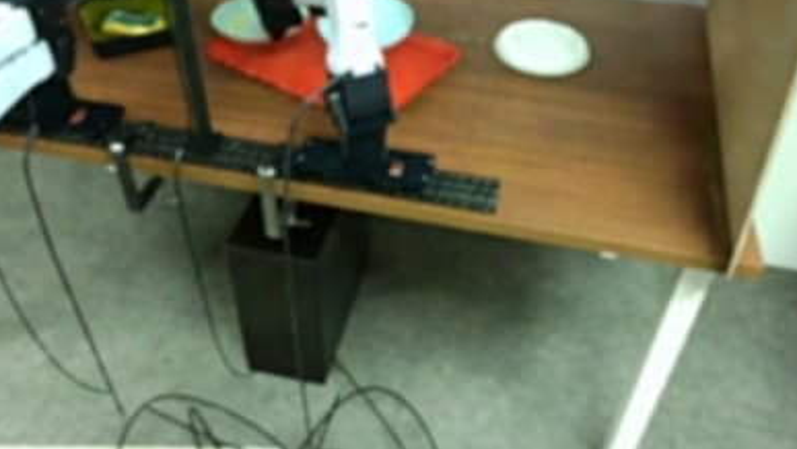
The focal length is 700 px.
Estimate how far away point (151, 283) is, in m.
1.83
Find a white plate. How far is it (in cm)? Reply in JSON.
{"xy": [557, 40], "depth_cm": 136.1}
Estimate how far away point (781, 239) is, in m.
1.92
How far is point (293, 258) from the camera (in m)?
1.36
